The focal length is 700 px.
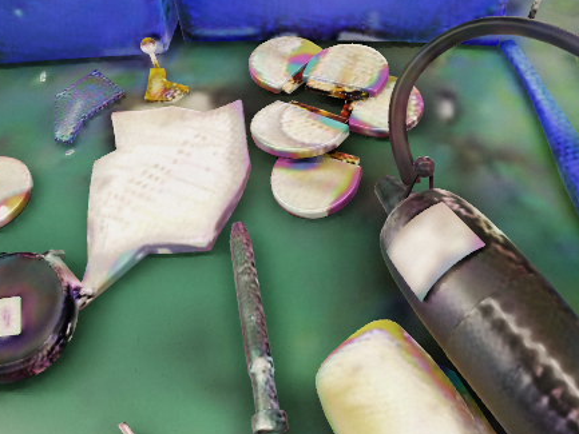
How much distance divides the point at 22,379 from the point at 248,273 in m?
0.079

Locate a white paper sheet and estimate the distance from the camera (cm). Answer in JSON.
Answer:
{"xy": [153, 184], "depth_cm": 24.4}

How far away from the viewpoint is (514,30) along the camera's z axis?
19.8cm

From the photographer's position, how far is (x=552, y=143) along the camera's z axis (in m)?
0.245

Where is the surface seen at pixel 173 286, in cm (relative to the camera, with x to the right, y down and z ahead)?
(-3.8, 2.3, 22.6)

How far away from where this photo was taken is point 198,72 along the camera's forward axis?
0.956 feet

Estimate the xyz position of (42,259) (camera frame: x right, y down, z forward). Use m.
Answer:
(-0.082, 0.014, 0.222)

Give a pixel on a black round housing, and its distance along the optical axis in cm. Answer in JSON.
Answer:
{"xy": [42, 306], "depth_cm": 21.1}

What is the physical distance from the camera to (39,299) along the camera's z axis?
213mm

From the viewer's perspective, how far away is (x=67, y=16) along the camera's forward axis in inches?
11.24

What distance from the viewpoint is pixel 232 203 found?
9.37 inches

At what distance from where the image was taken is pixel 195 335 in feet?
0.702

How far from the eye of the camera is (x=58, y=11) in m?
0.283

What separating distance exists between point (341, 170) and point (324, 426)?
92 millimetres
